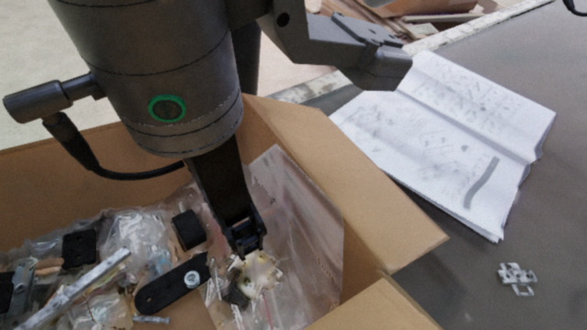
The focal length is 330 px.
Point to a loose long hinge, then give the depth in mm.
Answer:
[49, 311], 281 mm

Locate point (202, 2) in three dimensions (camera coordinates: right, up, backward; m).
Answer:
(-0.029, 0.052, -0.105)

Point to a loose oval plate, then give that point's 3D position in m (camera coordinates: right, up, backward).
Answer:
[163,294], at (-0.130, -0.130, -0.328)

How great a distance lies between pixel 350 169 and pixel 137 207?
24.4 cm

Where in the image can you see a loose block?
[194, 234]

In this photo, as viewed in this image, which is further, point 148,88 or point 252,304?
point 252,304

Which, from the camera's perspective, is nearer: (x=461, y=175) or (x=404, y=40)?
(x=461, y=175)

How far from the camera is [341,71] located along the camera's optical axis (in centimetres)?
20.1

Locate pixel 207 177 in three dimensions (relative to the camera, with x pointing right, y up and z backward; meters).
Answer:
(-0.047, -0.007, -0.180)

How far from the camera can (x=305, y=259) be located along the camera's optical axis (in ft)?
1.131

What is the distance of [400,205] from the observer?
0.341 m

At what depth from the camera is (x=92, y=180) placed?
329 mm

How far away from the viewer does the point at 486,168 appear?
0.520 meters

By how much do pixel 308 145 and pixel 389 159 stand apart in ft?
0.666

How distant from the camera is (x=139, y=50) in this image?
0.342 feet

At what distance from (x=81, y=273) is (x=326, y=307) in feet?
0.775

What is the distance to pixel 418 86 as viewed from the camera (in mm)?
638

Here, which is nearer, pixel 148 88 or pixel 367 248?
pixel 148 88

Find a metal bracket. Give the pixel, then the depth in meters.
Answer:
[515,273], 0.407 meters

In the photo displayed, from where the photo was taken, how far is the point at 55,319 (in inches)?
11.40

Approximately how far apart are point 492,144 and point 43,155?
621 millimetres

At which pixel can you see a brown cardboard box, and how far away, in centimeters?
[283, 150], 31.5 centimeters
